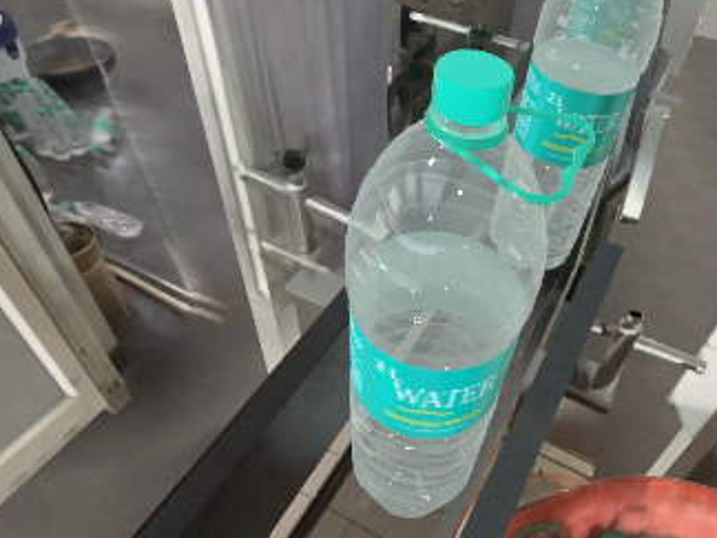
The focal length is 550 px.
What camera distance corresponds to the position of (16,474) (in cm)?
134.6

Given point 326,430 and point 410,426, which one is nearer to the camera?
point 410,426

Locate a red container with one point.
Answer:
(707, 525)

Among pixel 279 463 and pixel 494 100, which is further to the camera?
pixel 279 463

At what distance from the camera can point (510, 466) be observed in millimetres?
277

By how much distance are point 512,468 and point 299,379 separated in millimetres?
126

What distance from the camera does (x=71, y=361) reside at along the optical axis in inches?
53.47

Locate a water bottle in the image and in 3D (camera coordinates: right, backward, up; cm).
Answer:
(421, 322), at (2.9, -23.0, -2.2)

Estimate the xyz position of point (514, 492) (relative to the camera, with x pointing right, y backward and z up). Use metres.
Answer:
(0.081, -0.268, -0.113)

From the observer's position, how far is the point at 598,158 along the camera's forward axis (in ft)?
1.54

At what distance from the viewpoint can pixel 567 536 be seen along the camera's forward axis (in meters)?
0.39

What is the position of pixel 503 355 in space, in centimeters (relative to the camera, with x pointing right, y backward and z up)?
(7.4, -26.5, -4.2)

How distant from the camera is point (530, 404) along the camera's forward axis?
0.30 m

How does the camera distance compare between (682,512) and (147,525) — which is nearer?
(147,525)

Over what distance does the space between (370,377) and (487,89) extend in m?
0.16

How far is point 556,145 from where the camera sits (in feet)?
1.51

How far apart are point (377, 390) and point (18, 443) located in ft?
4.28

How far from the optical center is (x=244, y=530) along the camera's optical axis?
0.33 meters

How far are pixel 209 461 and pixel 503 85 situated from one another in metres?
0.23
